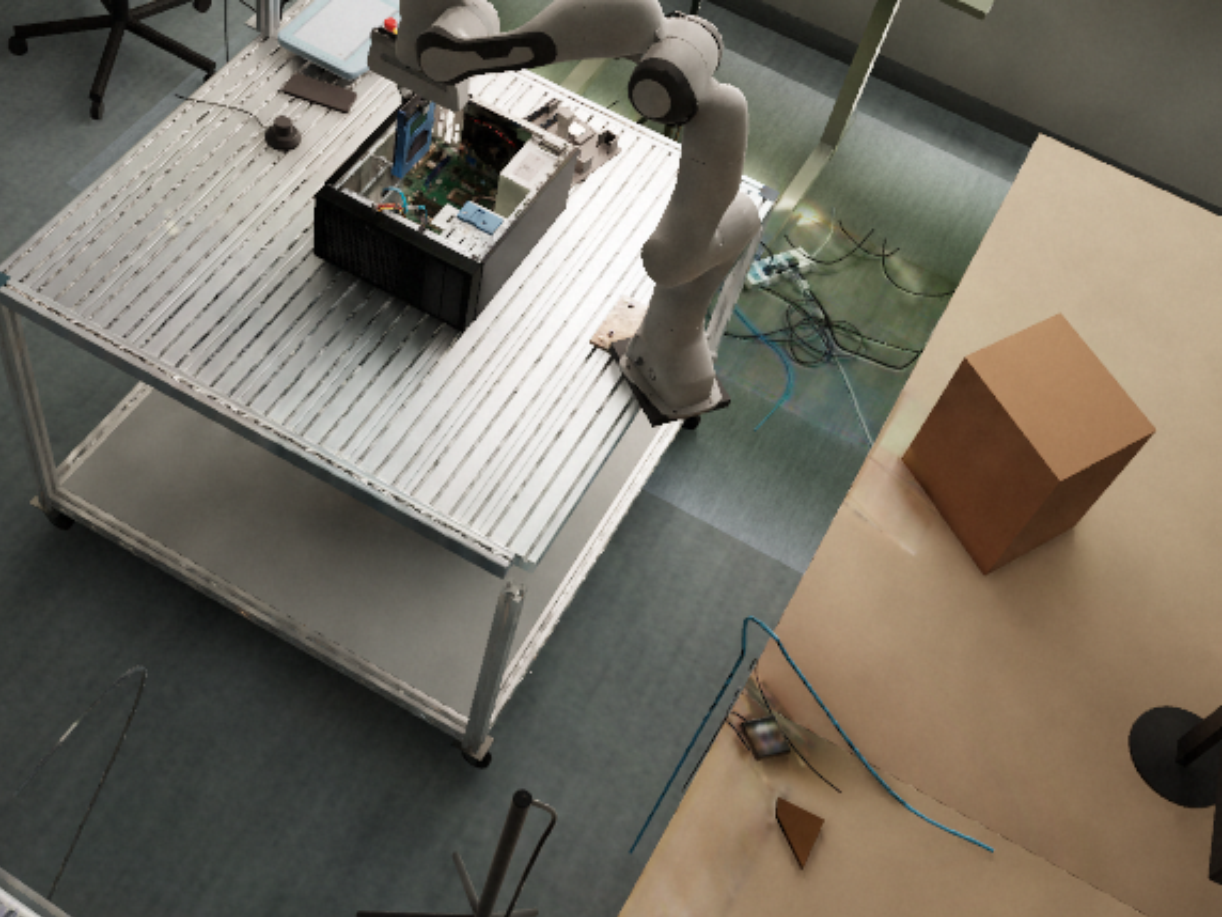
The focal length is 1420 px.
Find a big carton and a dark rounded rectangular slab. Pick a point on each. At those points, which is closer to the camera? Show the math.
Big carton: pixel (977, 443), depth ≈ 267.9 cm
Dark rounded rectangular slab: pixel (332, 101), depth ≈ 311.8 cm
Comparison: 267.9 < 311.8
Closer: big carton
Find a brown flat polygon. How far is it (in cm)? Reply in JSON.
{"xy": [793, 819], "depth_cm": 242.1}
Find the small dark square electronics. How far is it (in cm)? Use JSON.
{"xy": [759, 736], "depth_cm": 249.0}
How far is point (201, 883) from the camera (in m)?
3.013
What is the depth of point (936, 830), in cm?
246.4
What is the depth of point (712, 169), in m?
2.374
